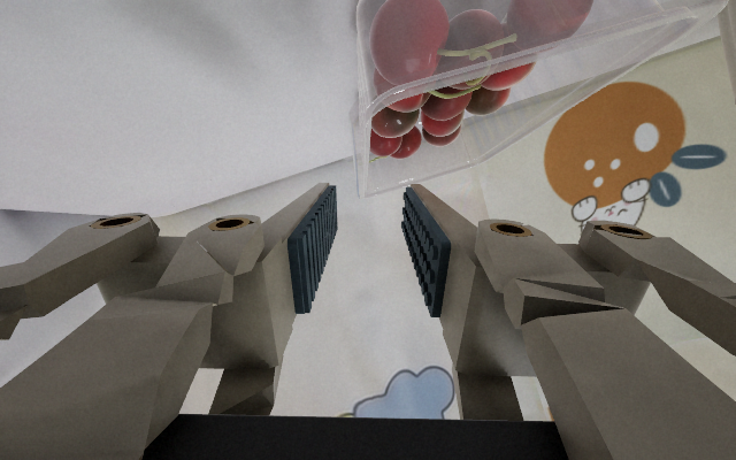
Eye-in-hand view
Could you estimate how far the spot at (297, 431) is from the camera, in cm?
About 1.7 cm
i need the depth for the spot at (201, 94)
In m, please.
About 0.118 m
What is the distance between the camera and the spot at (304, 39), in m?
About 0.105 m
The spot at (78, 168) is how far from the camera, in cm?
About 14.6 cm
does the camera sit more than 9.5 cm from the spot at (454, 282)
No
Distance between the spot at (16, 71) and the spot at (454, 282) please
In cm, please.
About 15.4 cm
